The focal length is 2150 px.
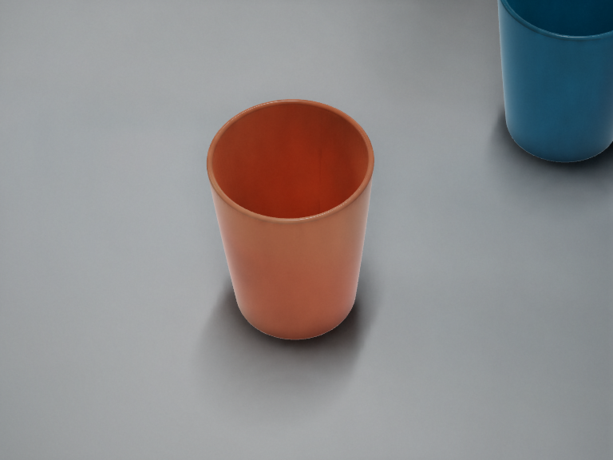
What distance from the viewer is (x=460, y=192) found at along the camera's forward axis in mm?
585

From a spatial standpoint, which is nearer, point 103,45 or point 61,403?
point 61,403

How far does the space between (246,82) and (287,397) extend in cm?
11.2

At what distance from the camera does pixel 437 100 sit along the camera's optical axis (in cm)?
60.8

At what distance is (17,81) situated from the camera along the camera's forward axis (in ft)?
2.02

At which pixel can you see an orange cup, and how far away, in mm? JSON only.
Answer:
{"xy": [310, 228], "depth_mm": 512}

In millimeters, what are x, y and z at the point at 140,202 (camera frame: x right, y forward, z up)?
(-45, 585, 8)

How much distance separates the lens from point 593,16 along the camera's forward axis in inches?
23.19

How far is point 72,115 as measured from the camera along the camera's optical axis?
0.61m

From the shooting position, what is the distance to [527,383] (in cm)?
54.2

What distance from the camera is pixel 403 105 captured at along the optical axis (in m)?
0.61

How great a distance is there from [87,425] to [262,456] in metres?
0.04

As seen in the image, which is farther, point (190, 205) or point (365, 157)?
point (190, 205)

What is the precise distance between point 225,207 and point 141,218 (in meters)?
0.07

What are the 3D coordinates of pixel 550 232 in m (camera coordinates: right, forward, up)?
(0.065, 0.575, -0.001)

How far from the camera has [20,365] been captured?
1.804 feet

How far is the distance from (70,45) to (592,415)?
194mm

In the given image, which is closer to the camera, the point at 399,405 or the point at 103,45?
the point at 399,405
